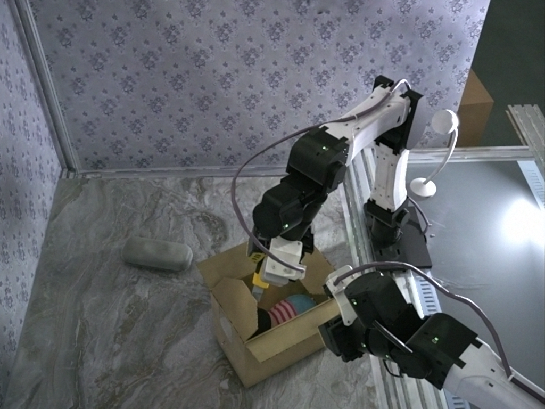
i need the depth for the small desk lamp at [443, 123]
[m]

1.39 m.

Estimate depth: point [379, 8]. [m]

1.36 m.

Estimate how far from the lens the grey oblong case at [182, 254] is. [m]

1.36 m.

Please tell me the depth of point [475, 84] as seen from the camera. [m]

1.88 m.

